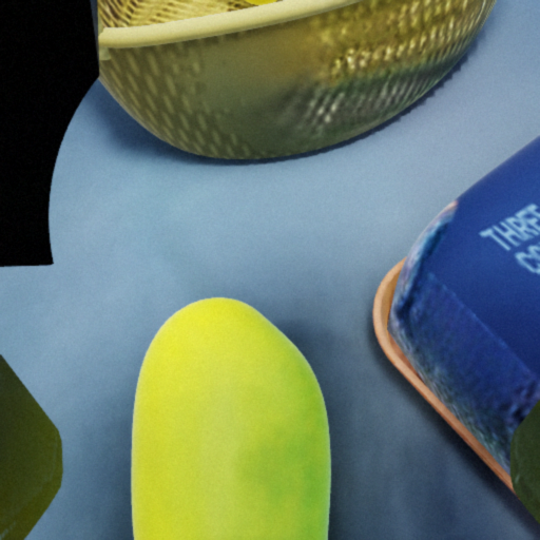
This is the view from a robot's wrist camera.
camera range to the yellow mango @ (229, 403) - 14.5 cm
farther from viewpoint the surface at (179, 26) vs the surface at (172, 335) - the surface at (179, 26)
farther from viewpoint the orange tray @ (387, 289) vs the surface at (535, 10) - the surface at (535, 10)
distance camera to the surface at (276, 268) - 22.8 cm
the surface at (119, 216) depth value - 25.3 cm
viewer distance to the surface at (133, 74) - 21.2 cm
